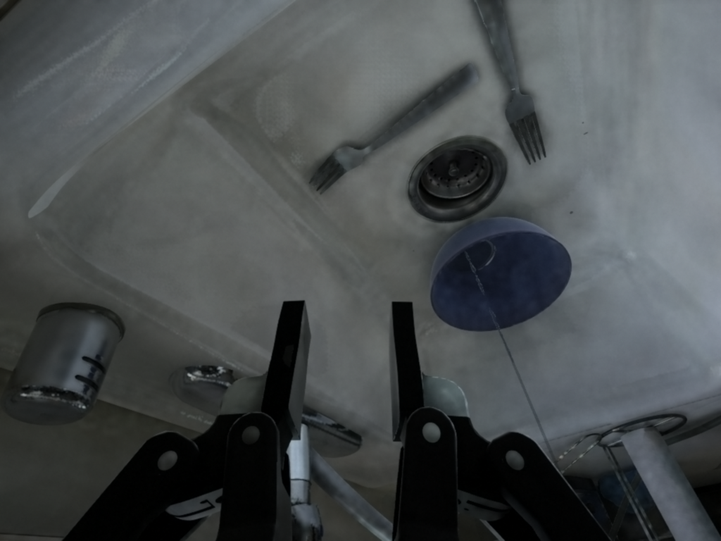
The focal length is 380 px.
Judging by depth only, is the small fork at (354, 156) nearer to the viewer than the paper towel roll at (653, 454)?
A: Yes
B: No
A
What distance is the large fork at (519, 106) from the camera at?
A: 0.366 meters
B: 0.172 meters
A
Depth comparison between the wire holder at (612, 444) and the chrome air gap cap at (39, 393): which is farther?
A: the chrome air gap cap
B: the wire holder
B
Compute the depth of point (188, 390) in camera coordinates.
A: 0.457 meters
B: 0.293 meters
B
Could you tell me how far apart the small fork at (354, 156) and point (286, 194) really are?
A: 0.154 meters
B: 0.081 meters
B
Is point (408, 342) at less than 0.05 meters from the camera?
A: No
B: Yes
A
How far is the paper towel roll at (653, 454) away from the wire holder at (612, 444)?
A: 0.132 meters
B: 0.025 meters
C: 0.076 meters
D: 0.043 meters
C
